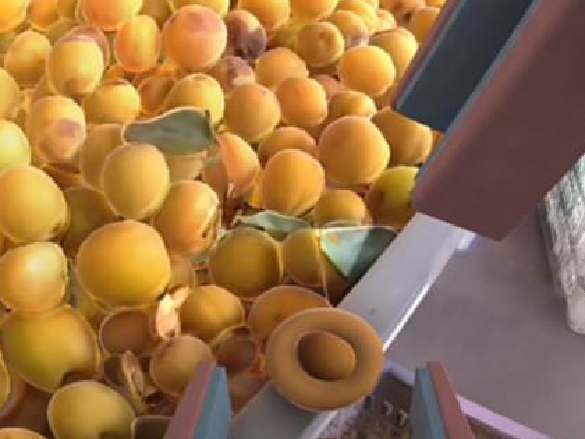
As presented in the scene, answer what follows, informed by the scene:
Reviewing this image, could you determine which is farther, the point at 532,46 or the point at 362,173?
the point at 362,173

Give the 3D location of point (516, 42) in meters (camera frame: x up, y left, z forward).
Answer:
(0.025, -0.033, 0.064)

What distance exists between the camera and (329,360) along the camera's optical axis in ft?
0.469

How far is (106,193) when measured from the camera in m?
0.206

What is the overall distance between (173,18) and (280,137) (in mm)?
89

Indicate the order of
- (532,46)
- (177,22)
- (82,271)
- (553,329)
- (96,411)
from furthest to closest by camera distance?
(553,329), (177,22), (82,271), (96,411), (532,46)

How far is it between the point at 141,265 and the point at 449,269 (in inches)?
26.50

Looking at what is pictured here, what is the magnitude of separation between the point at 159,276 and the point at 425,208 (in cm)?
14.8

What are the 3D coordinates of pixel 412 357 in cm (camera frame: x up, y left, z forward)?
(-19.7, -16.6, 66.9)

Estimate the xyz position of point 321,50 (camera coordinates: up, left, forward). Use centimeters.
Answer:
(10.6, -1.8, 30.0)

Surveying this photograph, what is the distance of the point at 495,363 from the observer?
2.126 ft

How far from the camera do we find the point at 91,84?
229mm

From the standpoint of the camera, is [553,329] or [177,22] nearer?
[177,22]

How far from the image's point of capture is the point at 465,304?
0.732 m

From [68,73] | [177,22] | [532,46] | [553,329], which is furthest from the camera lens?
[553,329]

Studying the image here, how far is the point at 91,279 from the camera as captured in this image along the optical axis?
0.195 meters

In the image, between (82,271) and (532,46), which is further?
(82,271)

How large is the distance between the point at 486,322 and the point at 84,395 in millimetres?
648

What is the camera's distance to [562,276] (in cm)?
73.7

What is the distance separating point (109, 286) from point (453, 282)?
2.182 feet

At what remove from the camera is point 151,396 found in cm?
20.1

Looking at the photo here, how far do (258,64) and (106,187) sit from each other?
5.54 inches

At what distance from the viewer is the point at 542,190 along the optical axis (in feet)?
0.255
